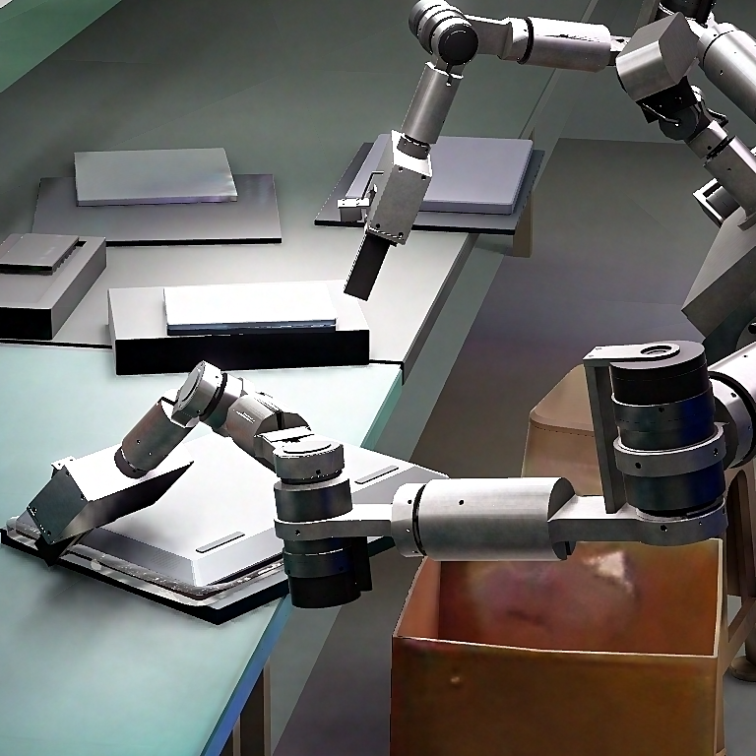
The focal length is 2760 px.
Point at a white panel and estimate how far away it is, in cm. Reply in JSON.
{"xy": [316, 307], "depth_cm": 334.0}
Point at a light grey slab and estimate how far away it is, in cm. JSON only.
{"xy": [217, 184], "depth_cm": 402.8}
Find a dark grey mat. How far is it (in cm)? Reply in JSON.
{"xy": [129, 222], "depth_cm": 387.4}
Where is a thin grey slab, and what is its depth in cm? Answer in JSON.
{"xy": [51, 247], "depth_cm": 363.3}
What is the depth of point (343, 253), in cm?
376.7
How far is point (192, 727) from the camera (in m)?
2.418
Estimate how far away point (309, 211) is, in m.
3.963
